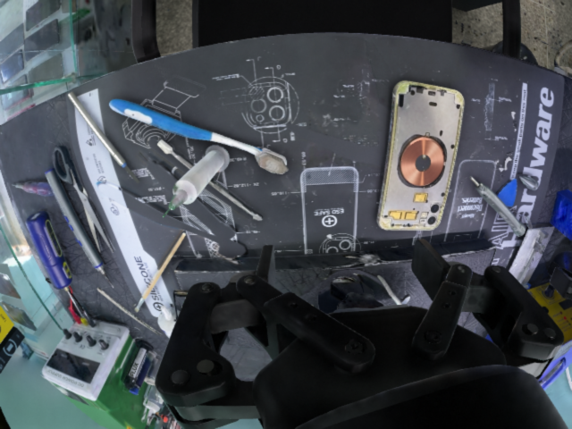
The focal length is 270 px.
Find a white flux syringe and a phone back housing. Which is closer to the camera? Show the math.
White flux syringe: at (200, 179), depth ≈ 18.5 cm
Phone back housing: at (419, 191), depth ≈ 24.8 cm
Depths: 18.5 < 24.8
Closer: white flux syringe
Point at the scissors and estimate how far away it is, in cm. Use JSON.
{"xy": [87, 203], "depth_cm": 27.2}
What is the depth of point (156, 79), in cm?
21.3
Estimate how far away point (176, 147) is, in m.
0.245
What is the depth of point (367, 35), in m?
0.191
